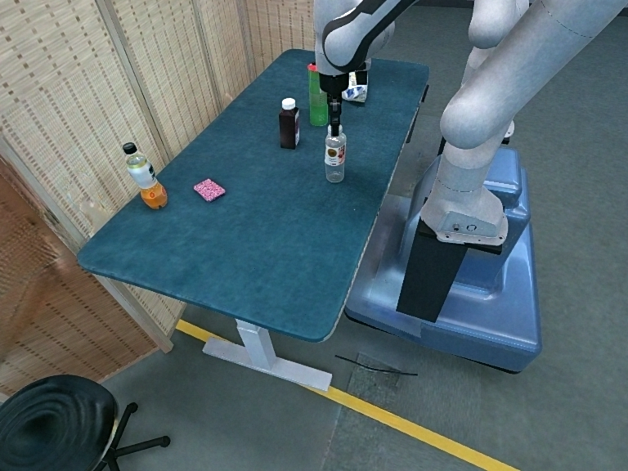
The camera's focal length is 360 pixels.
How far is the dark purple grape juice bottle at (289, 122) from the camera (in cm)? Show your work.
Physical span: about 14.0 cm
Opposite edges: (289, 108), (289, 148)
Span in the image = 148 - 108 = 40 px
Depth = focal length * physical span / span in the image = 360 * 14.0 / 40 = 126.0 cm
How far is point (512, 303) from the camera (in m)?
1.295
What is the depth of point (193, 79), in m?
1.463
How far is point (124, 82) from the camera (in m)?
1.092
